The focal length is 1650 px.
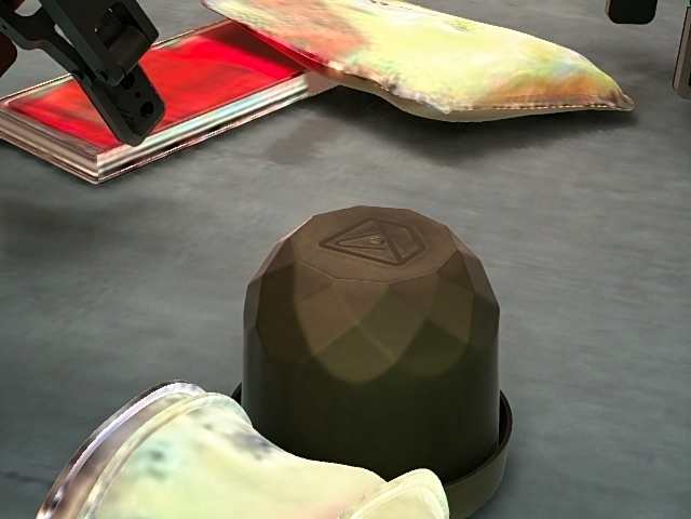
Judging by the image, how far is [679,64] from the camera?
67.1 centimetres

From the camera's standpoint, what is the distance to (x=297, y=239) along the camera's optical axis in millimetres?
453

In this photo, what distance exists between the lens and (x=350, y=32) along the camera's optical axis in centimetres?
71.3

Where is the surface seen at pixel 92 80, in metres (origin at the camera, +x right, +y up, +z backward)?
(-0.090, 0.064, -0.589)

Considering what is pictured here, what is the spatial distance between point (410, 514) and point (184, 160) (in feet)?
1.134

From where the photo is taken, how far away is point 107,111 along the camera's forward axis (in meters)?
0.608

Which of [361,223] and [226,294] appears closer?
[361,223]

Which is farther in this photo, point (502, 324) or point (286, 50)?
point (286, 50)

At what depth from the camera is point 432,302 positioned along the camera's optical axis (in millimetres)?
434

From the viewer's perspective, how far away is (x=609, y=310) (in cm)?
56.5

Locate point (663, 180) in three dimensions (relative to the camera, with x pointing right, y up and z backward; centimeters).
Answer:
(12.7, 3.2, -65.7)

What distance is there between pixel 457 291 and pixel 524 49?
279 mm

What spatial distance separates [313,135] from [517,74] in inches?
3.49

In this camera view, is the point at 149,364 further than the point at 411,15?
No

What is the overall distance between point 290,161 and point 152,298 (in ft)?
0.400

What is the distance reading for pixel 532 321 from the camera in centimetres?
55.8

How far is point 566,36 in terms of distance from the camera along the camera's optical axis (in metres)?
0.800

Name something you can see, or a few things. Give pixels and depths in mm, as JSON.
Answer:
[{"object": "wrapped food bag", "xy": [502, 77], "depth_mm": 679}]
